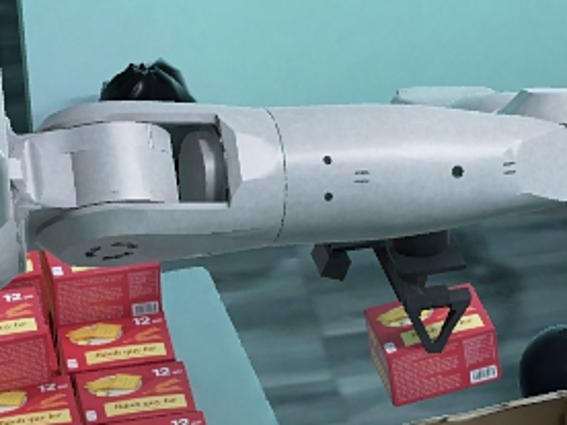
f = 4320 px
how far between point (559, 278) and the biscuit box at (430, 378)
[m] Just the number. 1.93
I'm wondering how far point (220, 306) is from point (416, 380). [m] Just the number. 0.44
Tell me the distance from the camera to point (533, 253). [m] Just the number. 6.17
Is the biscuit box at (430, 378) less than 2 meters from the camera? Return a boolean. False
depth of point (220, 306)
[m] Just the number. 4.59
What's the difference between how far point (220, 374) is and how far point (144, 255) is from the camera, in m? Just the number. 0.95
What depth does the camera see point (559, 278) at, in m? Just the number. 6.11
What is the distance between the camera and point (42, 241), in m? Just the number. 3.50
